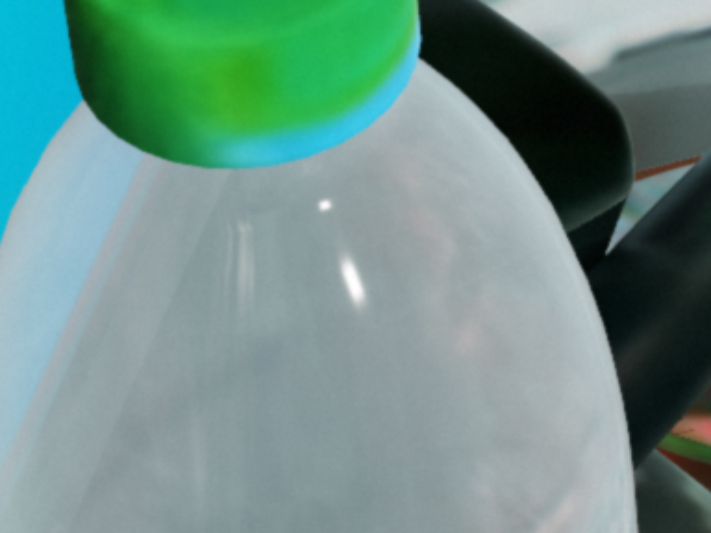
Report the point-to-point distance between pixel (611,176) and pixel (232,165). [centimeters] 24.5cm
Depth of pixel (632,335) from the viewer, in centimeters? 70.8cm
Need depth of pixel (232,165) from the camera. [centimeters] 46.8cm
